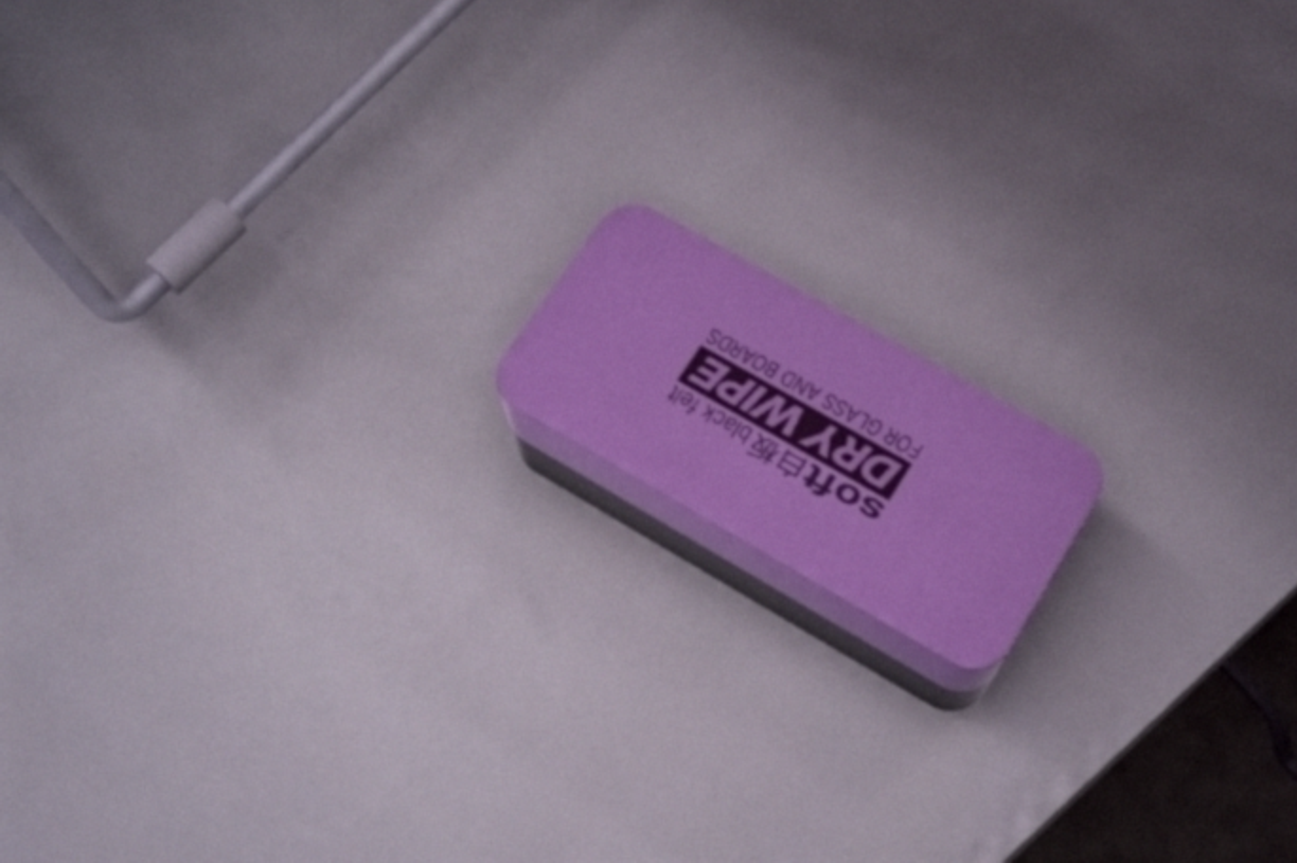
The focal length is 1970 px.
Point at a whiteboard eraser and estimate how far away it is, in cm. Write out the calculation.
Pixel: (695, 428)
Endpoints: (542, 301), (1041, 595)
Size in the image = √((1041 - 542)² + (595 - 301)²) = 579 px
Physical size ≈ 10.6 cm
Depth = focal length · physical size / size in the image = 1970 · 10.6 / 579 = 36.1 cm
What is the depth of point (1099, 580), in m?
0.380
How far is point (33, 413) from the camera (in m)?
0.396
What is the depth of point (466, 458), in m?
0.391
